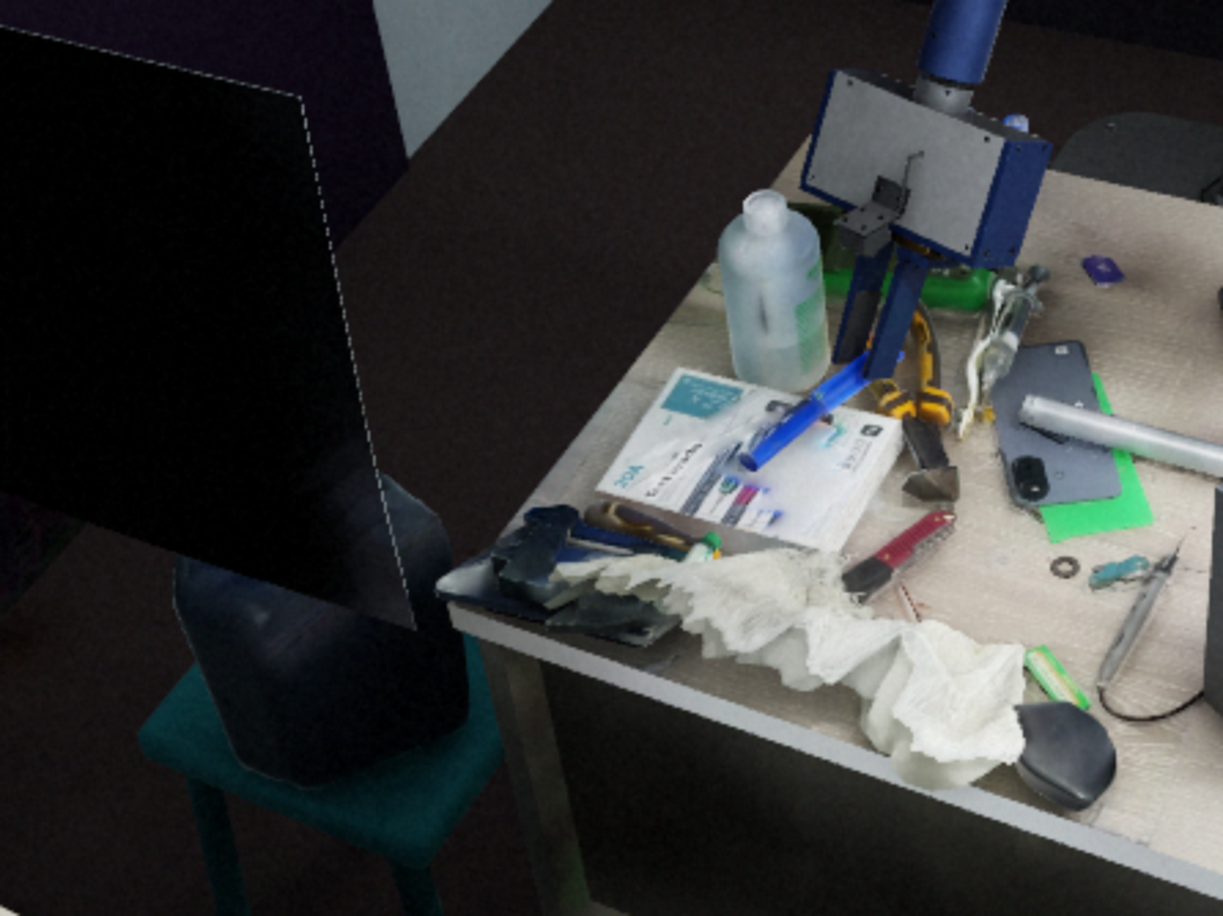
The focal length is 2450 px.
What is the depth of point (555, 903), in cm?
191.8
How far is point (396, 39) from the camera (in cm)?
321.2
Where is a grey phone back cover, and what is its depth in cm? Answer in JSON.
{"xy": [1065, 377], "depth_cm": 173.7}
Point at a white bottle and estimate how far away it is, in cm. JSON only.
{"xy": [752, 270], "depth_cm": 169.7}
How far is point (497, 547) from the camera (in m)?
1.680
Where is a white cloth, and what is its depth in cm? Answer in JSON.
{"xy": [771, 615], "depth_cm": 154.2}
